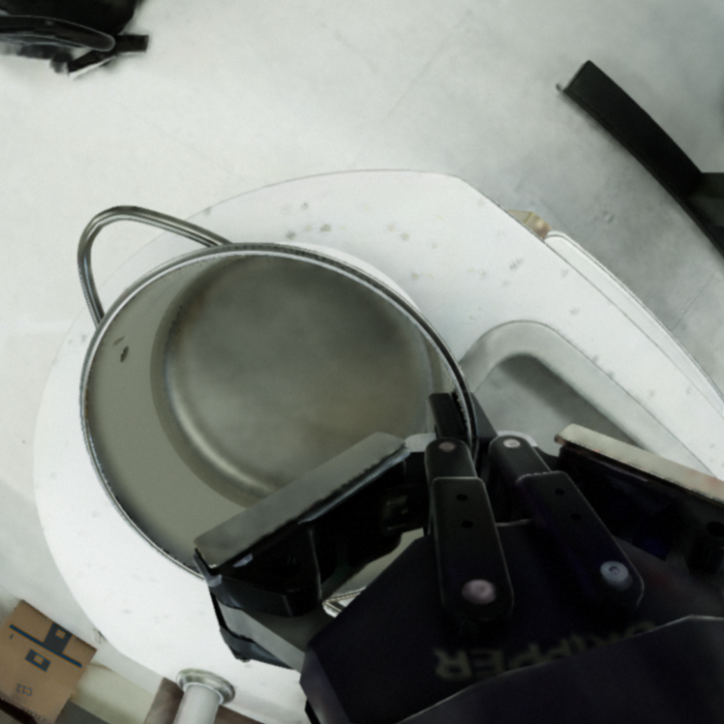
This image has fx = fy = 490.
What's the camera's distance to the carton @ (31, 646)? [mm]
995
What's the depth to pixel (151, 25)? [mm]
636
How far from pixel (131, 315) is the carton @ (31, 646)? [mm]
1448
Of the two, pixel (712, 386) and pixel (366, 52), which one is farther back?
pixel (366, 52)
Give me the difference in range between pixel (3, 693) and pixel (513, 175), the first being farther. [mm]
117
